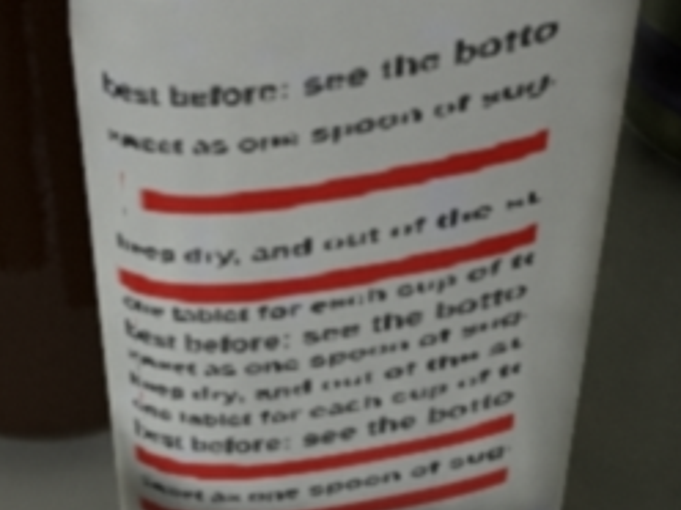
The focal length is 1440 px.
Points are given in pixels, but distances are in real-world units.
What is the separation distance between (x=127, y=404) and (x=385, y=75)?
0.043 m

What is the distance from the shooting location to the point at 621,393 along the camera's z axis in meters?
0.241

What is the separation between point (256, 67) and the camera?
0.373 feet

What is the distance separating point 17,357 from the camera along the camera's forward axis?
0.696 feet

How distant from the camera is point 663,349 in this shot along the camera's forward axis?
250 mm

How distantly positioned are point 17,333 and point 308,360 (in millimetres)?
89

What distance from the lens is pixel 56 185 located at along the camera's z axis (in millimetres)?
198

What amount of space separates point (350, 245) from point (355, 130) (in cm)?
1.2

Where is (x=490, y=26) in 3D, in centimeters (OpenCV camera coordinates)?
(1.2, -1.8, 11.8)

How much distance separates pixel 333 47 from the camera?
11.4 centimetres

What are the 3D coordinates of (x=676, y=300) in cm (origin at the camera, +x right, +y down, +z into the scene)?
(5.9, 0.8, 26.1)

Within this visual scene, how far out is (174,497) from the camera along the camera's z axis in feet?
0.466

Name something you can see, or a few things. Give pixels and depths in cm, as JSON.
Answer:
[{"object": "white container", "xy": [457, 67], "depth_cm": 11.9}]

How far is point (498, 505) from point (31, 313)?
8.5 cm

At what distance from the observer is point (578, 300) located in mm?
142
